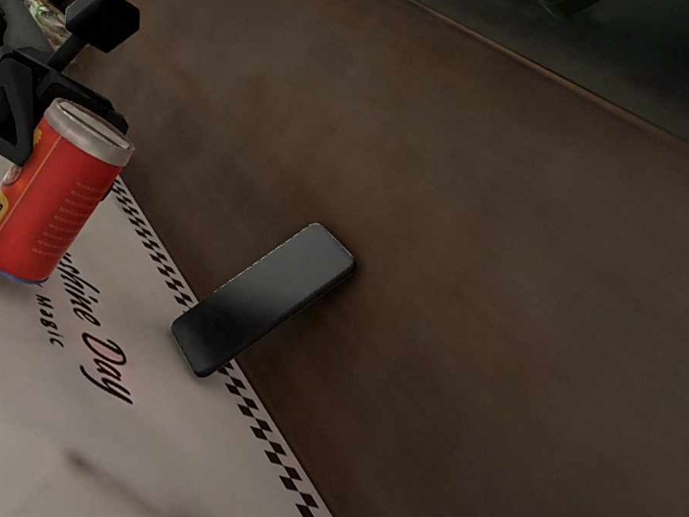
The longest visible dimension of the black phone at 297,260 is 16.3 centimeters.
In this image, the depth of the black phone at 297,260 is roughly 66.4 centimeters.
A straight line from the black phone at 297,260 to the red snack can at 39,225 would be 22.8 centimeters long.
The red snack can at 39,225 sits 52.5 centimeters from the camera.
